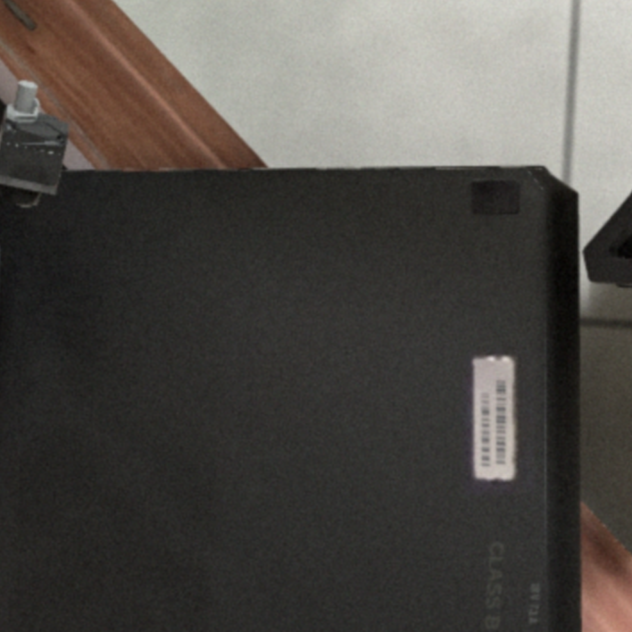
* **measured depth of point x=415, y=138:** 2.25 m.
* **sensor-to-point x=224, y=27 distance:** 2.28 m.
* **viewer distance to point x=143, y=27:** 2.29 m.
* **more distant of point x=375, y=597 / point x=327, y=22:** Point x=327, y=22.
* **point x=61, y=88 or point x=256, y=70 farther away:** Point x=256, y=70.
